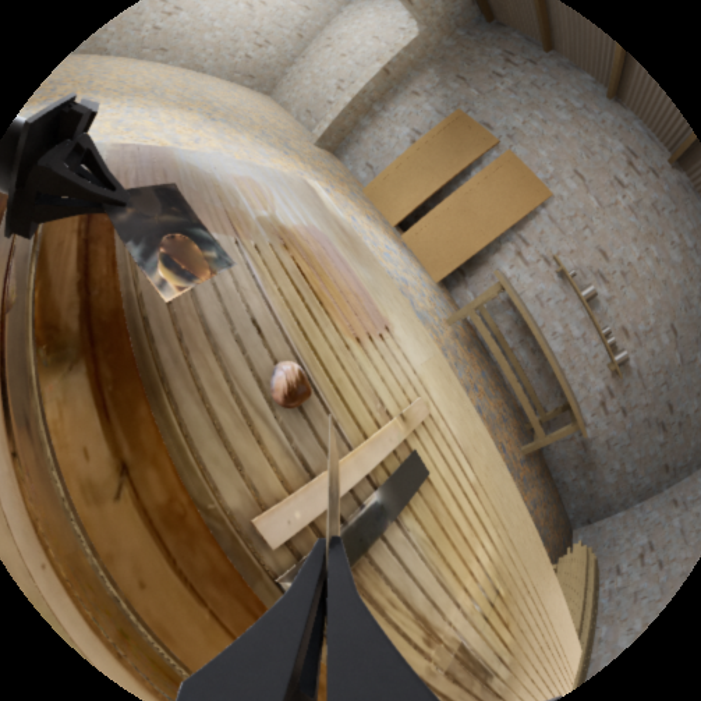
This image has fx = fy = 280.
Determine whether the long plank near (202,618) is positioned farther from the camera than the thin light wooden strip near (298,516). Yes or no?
No

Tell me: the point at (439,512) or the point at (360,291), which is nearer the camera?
The point at (439,512)

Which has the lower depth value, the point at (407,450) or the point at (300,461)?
The point at (300,461)

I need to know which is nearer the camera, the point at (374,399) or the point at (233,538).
The point at (233,538)

